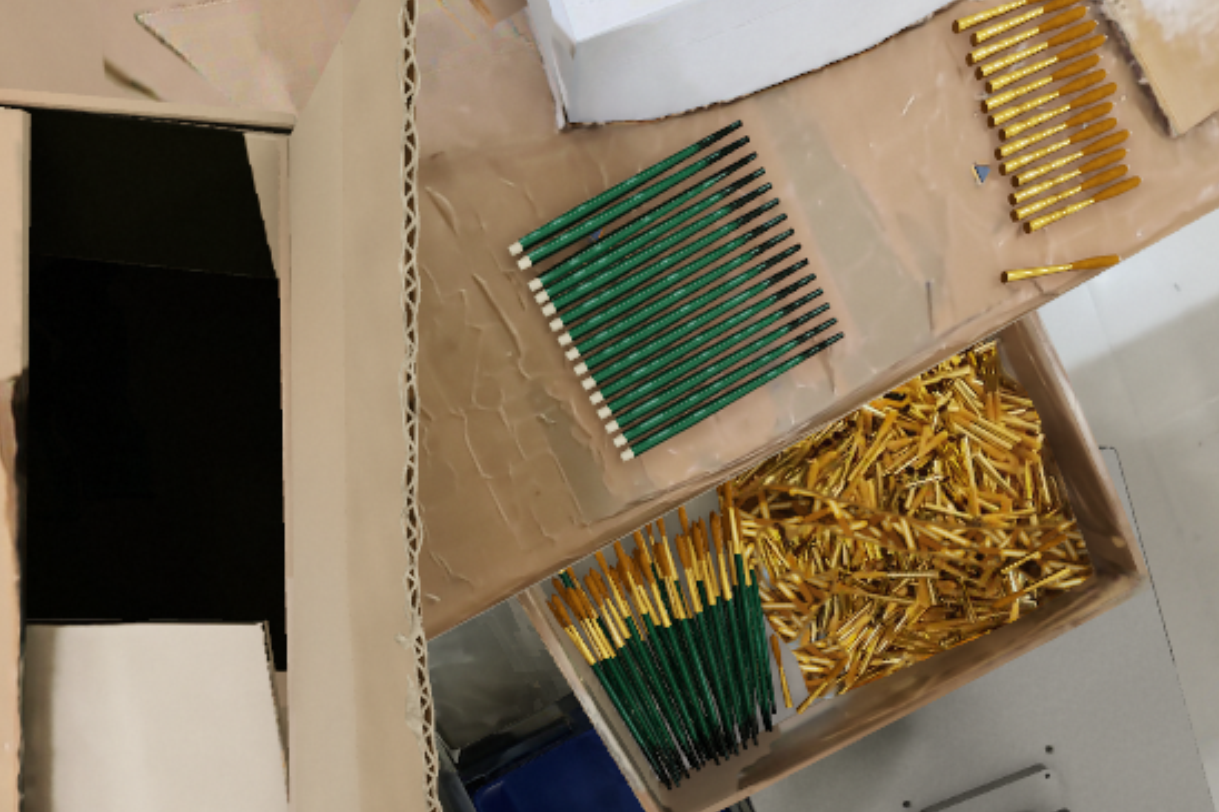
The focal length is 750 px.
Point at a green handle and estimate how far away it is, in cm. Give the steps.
Pixel: (626, 187)
Edge pixels: (509, 253), (740, 121)
Size in the image = √((740 − 509)² + (253 − 121)²) = 266 px
True size ≈ 13.5 cm
Depth = focal length × true size ÷ size in the image = 750 × 13.5 ÷ 266 = 38.1 cm
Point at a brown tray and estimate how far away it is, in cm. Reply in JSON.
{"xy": [1099, 512], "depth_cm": 57.3}
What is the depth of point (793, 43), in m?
0.356
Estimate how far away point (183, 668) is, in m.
0.269
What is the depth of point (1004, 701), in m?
0.909
